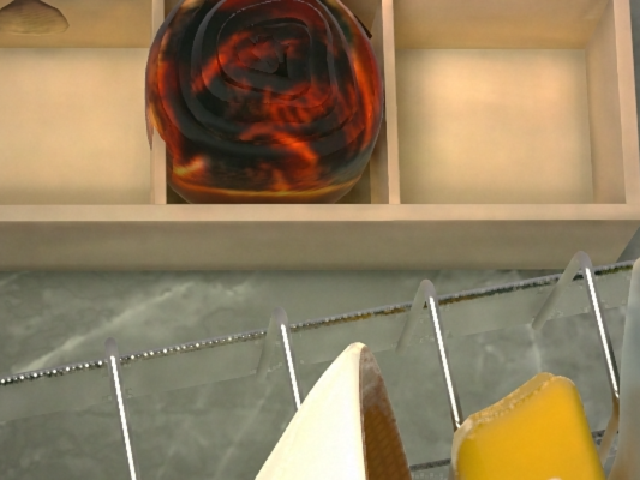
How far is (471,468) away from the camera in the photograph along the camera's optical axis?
41.6cm

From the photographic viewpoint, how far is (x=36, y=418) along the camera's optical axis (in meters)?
0.87

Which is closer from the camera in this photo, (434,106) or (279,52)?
(279,52)

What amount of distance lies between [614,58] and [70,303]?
0.20m

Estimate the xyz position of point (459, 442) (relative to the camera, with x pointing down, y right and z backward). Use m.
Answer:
(0.032, 0.022, -0.428)

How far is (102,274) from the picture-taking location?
889 millimetres

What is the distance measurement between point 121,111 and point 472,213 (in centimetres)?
13.2

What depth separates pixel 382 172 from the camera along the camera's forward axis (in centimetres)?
86.4

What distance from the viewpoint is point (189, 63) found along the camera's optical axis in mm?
837

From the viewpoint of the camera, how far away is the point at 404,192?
901mm

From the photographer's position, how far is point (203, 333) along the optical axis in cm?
88.6

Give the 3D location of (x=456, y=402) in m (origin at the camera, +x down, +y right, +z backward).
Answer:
(0.029, 0.024, -0.477)

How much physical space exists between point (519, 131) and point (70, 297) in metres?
0.16

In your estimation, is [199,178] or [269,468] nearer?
[269,468]

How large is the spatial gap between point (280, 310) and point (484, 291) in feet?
0.16

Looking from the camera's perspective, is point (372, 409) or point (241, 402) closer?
point (372, 409)

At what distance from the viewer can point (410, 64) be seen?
3.001 ft
